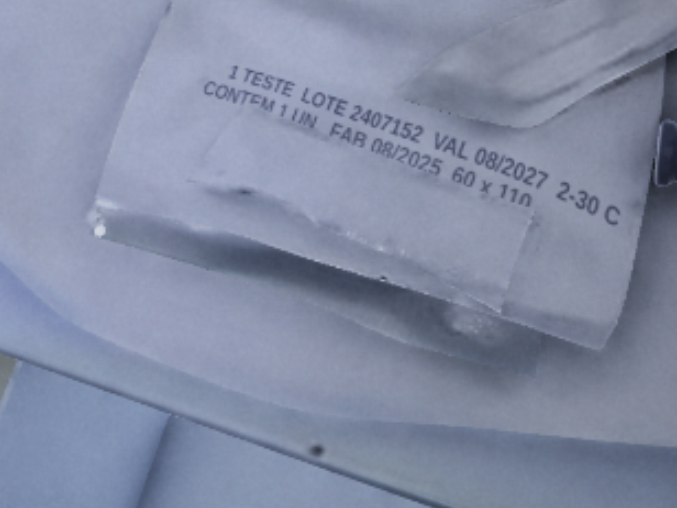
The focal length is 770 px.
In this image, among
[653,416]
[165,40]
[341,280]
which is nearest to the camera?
[653,416]

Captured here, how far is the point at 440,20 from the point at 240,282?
2.52 inches

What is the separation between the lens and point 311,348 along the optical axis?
145 mm

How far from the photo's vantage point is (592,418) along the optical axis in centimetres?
12.6

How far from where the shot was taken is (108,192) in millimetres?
161

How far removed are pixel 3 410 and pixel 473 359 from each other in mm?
141

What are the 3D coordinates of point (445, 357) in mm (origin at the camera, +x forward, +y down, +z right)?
(136, 18, 19)

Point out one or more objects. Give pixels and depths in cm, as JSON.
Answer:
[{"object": "white pouch", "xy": [207, 67], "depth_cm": 16.0}, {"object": "torn strip", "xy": [519, 84], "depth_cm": 13.4}]

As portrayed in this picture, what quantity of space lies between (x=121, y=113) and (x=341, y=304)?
67 mm

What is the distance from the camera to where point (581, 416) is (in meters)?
0.126

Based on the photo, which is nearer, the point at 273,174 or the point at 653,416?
the point at 653,416

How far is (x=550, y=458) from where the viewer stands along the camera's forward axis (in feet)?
0.424

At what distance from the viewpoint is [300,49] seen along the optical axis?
0.503ft

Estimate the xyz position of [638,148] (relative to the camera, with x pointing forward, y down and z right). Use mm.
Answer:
(128, -18, 52)

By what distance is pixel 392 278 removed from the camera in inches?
5.35

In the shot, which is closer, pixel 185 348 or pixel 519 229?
pixel 519 229

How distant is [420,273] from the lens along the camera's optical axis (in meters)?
0.134

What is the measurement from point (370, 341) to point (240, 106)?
0.053 meters
